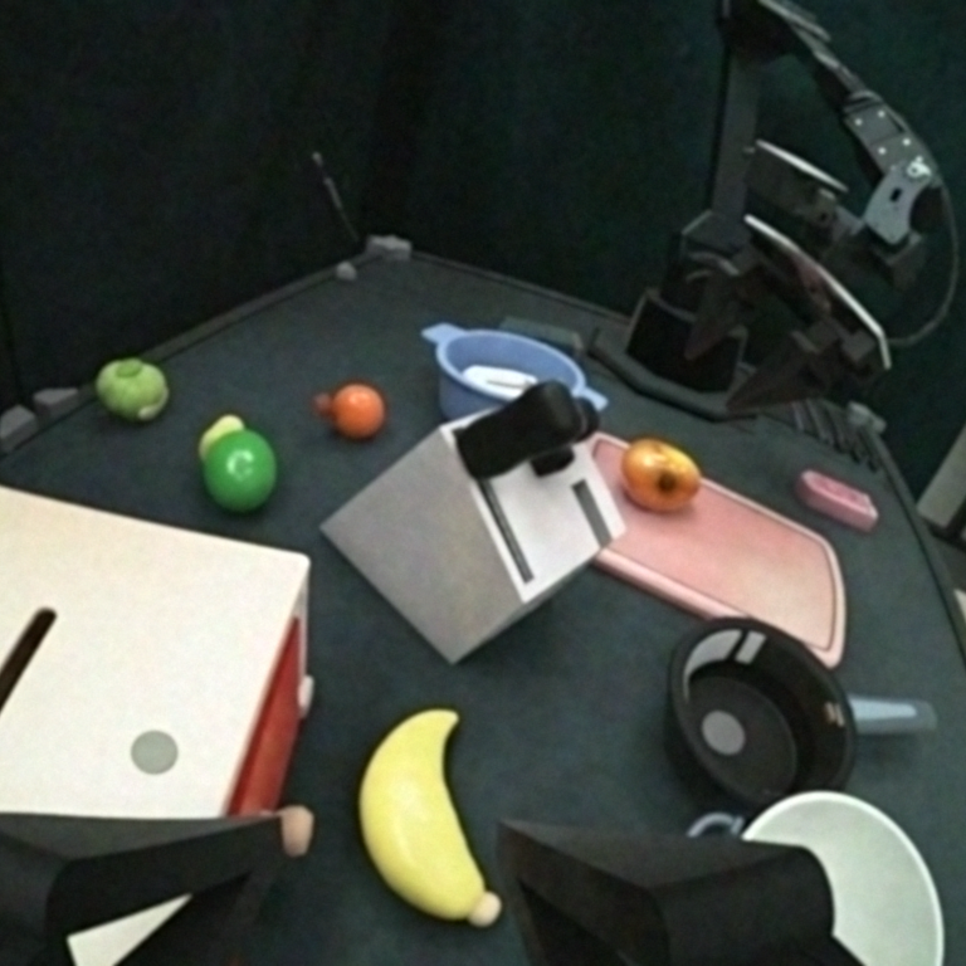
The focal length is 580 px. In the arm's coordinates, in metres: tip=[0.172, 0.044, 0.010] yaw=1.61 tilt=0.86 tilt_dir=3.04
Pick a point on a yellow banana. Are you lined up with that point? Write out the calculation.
Yellow banana: pixel (403, 840)
Spot straight below the gripper: (355, 916)
Offset right in the image ≈ 0.013 m
Offset up in the image ≈ 0.024 m
Image right, in the arm's axes = (cos(yaw), sin(yaw)) = (cos(1.61), sin(1.61)) = (-0.039, 0.999)
Image up, in the arm's axes = (-sin(yaw), cos(yaw)) = (-0.999, -0.039)
Move = offset right · image right + offset up · image up = 0.013 · (-0.039, 0.999) + 0.024 · (-0.999, -0.039) = (-0.024, 0.012) m
Goal = tip + move = (0.172, 0.044) + (-0.024, 0.012) = (0.148, 0.056) m
Distance to move = √((-0.024)² + 0.012²) = 0.027 m
Lined up (within 0.02 m)? 0.027 ≥ 0.02, so no
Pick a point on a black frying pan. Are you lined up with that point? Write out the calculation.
Black frying pan: pixel (750, 731)
Spot straight below the gripper: (355, 916)
Offset right in the image ≈ 0.194 m
Offset up in the image ≈ 0.083 m
Image right, in the arm's axes = (cos(yaw), sin(yaw)) = (cos(1.61), sin(1.61)) = (-0.039, 0.999)
Image up, in the arm's axes = (-sin(yaw), cos(yaw)) = (-0.999, -0.039)
Move = offset right · image right + offset up · image up = 0.194 · (-0.039, 0.999) + 0.083 · (-0.999, -0.039) = (-0.090, 0.191) m
Goal = tip + move = (0.172, 0.044) + (-0.090, 0.191) = (0.082, 0.235) m
Distance to move = √((-0.090)² + 0.191²) = 0.211 m
Lined up (within 0.02 m)? 0.211 ≥ 0.02, so no
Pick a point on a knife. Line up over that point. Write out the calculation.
Knife: pixel (531, 421)
Spot straight below the gripper: (355, 916)
Offset right in the image ≈ 0.037 m
Offset up in the image ≈ 0.121 m
Image right, in the arm's axes = (cos(yaw), sin(yaw)) = (cos(1.61), sin(1.61)) = (-0.039, 0.999)
Image up, in the arm's axes = (-sin(yaw), cos(yaw)) = (-0.999, -0.039)
Move = offset right · image right + offset up · image up = 0.037 · (-0.039, 0.999) + 0.121 · (-0.999, -0.039) = (-0.122, 0.032) m
Goal = tip + move = (0.172, 0.044) + (-0.122, 0.032) = (0.050, 0.076) m
Distance to move = √((-0.122)² + 0.032²) = 0.126 m
Already lined up (within 0.02 m)? 0.126 ≥ 0.02, so no
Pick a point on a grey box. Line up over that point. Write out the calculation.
Grey box: pixel (428, 522)
Spot straight below the gripper: (355, 916)
Offset right in the image ≈ 0.015 m
Offset up in the image ≈ 0.147 m
Image right, in the arm's axes = (cos(yaw), sin(yaw)) = (cos(1.61), sin(1.61)) = (-0.039, 0.999)
Image up, in the arm's axes = (-sin(yaw), cos(yaw)) = (-0.999, -0.039)
Move = offset right · image right + offset up · image up = 0.015 · (-0.039, 0.999) + 0.147 · (-0.999, -0.039) = (-0.147, 0.009) m
Goal = tip + move = (0.172, 0.044) + (-0.147, 0.009) = (0.025, 0.053) m
Distance to move = √((-0.147)² + 0.009²) = 0.147 m
Already lined up (within 0.02 m)? 0.147 ≥ 0.02, so no
